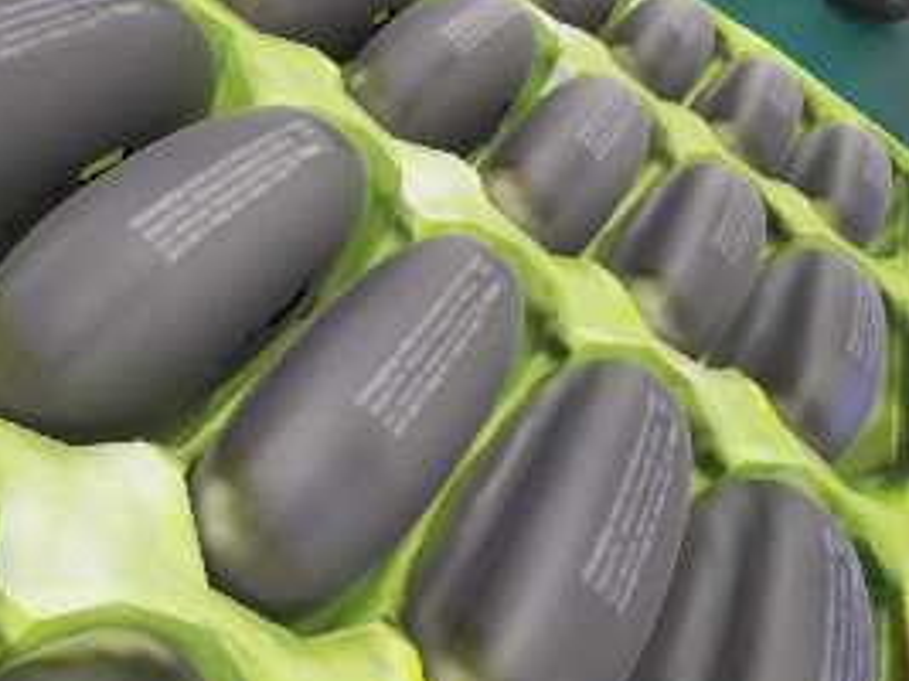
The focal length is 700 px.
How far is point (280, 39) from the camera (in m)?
0.121
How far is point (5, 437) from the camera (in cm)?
6.8
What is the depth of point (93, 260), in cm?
7.3
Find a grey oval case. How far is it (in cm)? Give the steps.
Location: (144, 274)
Edge pixels: (79, 191), (247, 364)
Span in the image = √((247 - 79)² + (364 - 191)²) = 241 px
Real span ≈ 2.8 cm
Depth = focal length × real span / span in the image = 700 × 2.8 / 241 = 8.1 cm
